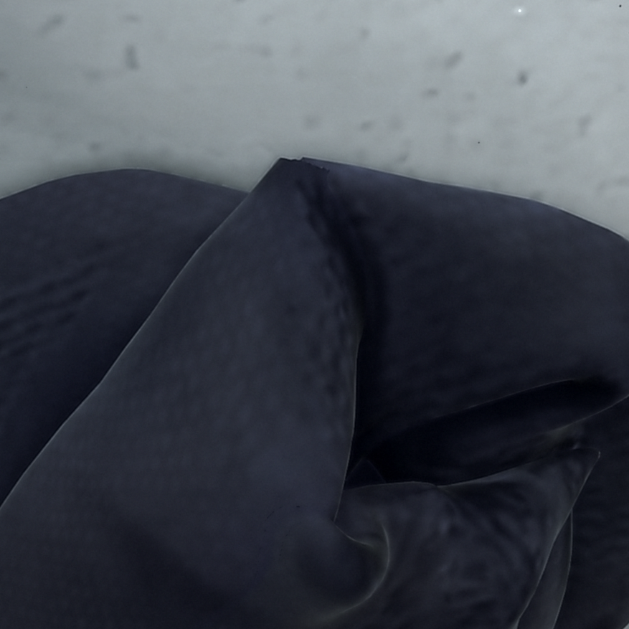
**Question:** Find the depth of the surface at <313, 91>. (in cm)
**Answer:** ~16.6 cm

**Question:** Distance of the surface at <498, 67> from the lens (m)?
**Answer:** ~0.164 m

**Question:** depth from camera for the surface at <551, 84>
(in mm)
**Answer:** ~165 mm

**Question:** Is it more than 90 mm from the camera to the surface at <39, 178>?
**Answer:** Yes

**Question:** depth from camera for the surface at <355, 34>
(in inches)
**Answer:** ~6.4 in

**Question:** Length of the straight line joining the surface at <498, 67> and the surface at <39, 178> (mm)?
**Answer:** ~95 mm

